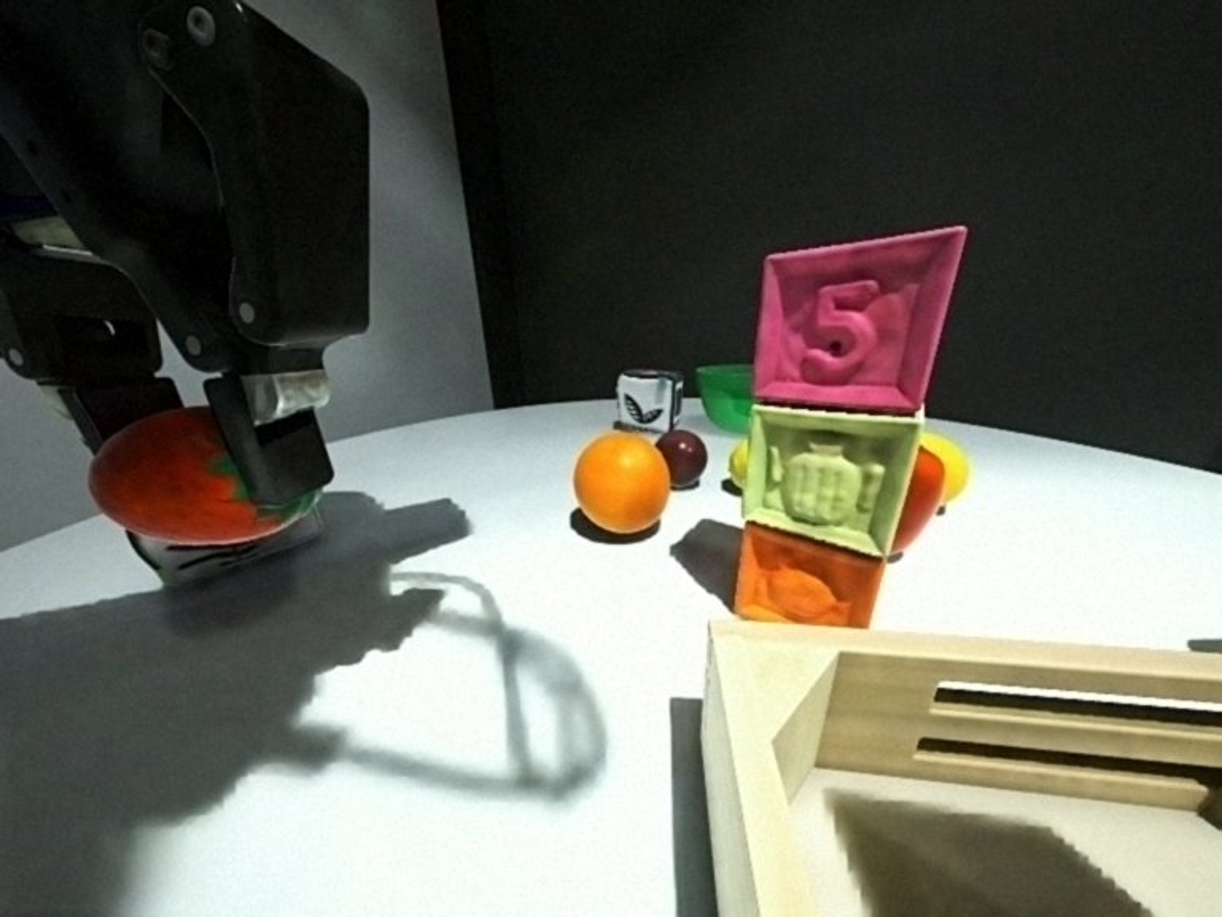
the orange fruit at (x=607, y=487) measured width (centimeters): 6.4
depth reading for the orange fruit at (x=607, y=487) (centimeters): 22.2
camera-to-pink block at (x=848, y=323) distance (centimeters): 12.0
